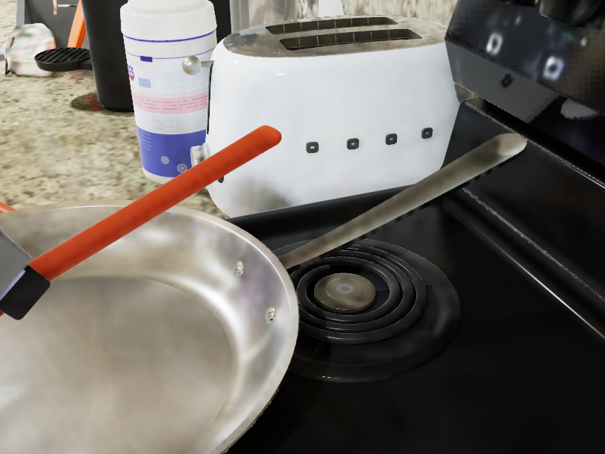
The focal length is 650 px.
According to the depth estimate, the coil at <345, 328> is 18.2 inches from the camera.
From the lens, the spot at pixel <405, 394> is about 16.6 inches away.
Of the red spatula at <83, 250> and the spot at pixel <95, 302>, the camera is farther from the spot at pixel <95, 302>.
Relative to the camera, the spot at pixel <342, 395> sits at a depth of 16.6 inches.
